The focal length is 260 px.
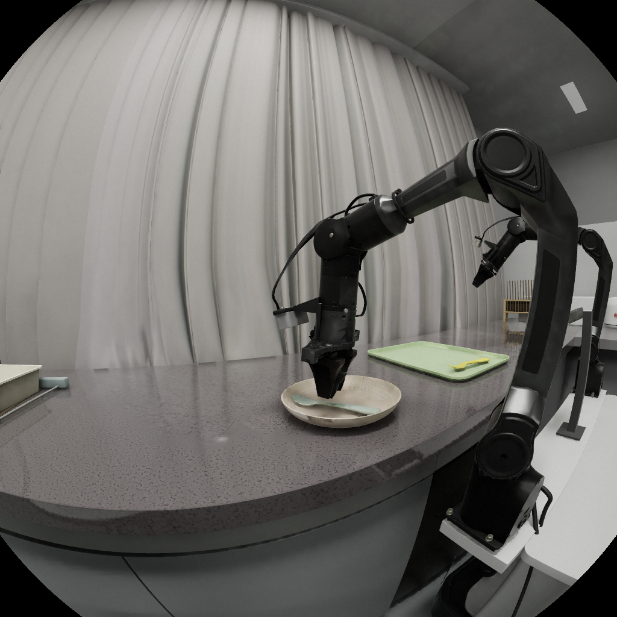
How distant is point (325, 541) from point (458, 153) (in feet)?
1.65

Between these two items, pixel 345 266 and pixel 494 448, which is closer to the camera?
pixel 494 448

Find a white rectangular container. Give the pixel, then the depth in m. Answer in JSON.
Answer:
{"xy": [26, 380], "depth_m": 0.325}

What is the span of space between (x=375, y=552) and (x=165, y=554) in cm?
32.6

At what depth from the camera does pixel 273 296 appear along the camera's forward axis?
37.6 cm

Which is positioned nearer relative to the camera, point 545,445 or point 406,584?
point 545,445

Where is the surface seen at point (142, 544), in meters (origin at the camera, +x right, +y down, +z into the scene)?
(-0.188, 0.267, 0.169)

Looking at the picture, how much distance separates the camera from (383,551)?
306mm

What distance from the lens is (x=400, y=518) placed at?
312mm

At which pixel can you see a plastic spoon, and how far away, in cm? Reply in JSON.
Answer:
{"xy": [307, 401], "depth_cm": 43.6}

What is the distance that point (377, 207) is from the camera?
29.8cm

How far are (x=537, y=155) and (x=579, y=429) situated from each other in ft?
1.75

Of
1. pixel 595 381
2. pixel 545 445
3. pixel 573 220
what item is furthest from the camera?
pixel 595 381

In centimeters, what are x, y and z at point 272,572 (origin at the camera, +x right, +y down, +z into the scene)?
(-4.9, 36.0, 22.8)

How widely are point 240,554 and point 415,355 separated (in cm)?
68.1

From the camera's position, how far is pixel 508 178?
16.9 centimetres

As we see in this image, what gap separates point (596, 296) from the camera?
0.39 m

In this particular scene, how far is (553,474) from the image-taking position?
0.741 ft

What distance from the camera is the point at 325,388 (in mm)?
381

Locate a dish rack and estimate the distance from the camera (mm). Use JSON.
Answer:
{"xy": [522, 306], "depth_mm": 1206}
